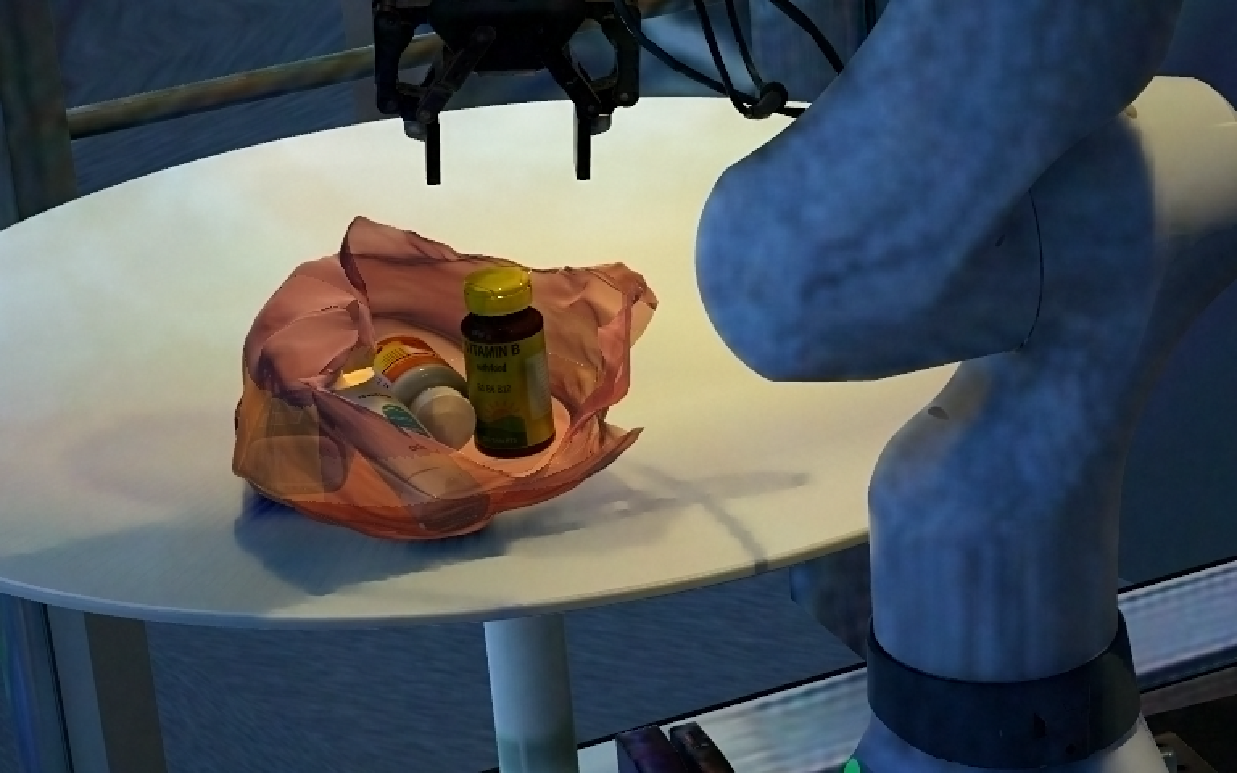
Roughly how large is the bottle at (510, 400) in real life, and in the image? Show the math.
Actual size ≈ 8.8 cm
Edges: (501, 315), (517, 458)
Size in the image = √((517 − 501)² + (458 − 315)²) = 144 px
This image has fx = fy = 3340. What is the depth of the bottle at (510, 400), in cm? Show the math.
Depth = focal length × actual size ÷ size in the image = 3340 × 8.8 ÷ 144 = 204.1 cm
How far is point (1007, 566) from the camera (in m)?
1.44
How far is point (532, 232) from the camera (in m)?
2.37
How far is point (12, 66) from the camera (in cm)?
310.0
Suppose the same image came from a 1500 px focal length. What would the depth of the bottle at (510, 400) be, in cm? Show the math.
Depth = focal length × actual size ÷ size in the image = 1500 × 8.8 ÷ 144 = 91.7 cm
